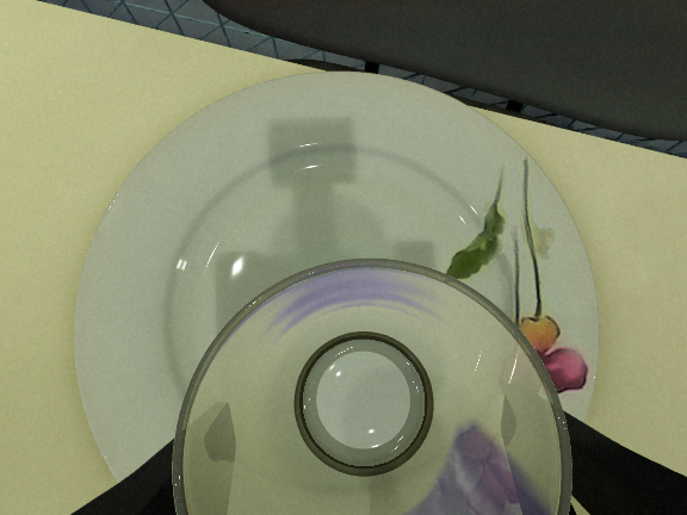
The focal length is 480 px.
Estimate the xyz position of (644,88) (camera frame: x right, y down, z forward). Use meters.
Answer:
(0.307, -0.172, 0.479)

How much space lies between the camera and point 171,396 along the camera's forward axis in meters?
0.246

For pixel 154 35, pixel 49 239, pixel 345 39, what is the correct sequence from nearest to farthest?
pixel 49 239, pixel 154 35, pixel 345 39

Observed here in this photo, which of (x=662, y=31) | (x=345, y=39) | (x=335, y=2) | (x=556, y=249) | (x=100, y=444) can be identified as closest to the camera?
(x=100, y=444)

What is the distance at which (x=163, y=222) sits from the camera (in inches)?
10.35

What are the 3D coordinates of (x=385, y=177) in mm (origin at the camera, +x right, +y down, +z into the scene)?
(25, -47, 278)

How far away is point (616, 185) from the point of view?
28.6 cm

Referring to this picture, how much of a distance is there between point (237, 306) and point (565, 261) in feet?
0.588

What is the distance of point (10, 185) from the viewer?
0.952ft

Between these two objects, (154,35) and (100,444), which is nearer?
(100,444)

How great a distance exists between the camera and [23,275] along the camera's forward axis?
27.8cm

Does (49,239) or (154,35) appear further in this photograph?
(154,35)

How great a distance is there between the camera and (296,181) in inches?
10.98

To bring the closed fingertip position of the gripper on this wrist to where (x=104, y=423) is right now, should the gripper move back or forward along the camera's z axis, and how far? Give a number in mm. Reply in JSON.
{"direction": "forward", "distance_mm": 126}

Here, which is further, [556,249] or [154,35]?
[154,35]

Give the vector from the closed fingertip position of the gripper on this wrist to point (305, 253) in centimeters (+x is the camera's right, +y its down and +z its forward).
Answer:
(-2.7, -3.9, 15.7)

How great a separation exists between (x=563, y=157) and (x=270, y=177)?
0.179 m

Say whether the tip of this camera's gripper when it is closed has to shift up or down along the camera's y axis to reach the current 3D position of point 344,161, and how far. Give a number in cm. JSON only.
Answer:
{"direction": "up", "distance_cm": 9.3}

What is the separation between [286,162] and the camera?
0.908ft

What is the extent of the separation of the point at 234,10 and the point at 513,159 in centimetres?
41.8

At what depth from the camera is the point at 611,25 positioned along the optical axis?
0.438 m

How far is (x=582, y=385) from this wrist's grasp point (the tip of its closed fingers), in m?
0.173

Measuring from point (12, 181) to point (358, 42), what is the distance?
389 mm

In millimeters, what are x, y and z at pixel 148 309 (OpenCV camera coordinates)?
(-103, 27, 254)

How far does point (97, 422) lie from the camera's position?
0.237 m

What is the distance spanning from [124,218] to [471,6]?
1.286 ft

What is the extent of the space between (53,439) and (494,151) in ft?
0.945
